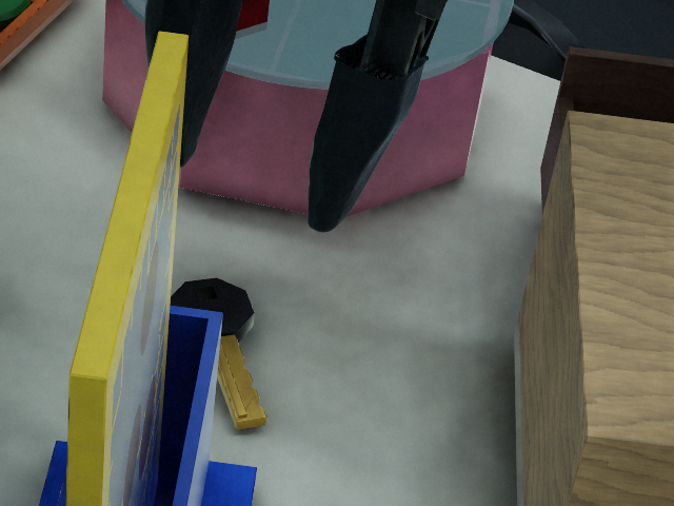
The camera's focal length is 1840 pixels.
Operator: Point (325, 190) or the yellow-edged screen at (120, 368): which one is farther away from the camera?
Robot: Point (325, 190).
Operator: distance point (325, 190) and the yellow-edged screen at (120, 368)
Answer in inches.
Robot: Approx. 6.3 inches.
Operator: please estimate depth for point (394, 235)
Answer in inches.
Robot: Approx. 21.2 inches.
Operator: For this image, determine the depth of point (309, 90). Answer in inches.
Robot: Approx. 20.1 inches.
Operator: Tell me which of point (487, 329) and point (165, 57) sits nearer to the lens.
Robot: Point (165, 57).
Operator: Can you tell how far point (510, 443) is from the camera? Answer in inches.
Robot: Approx. 18.9 inches.
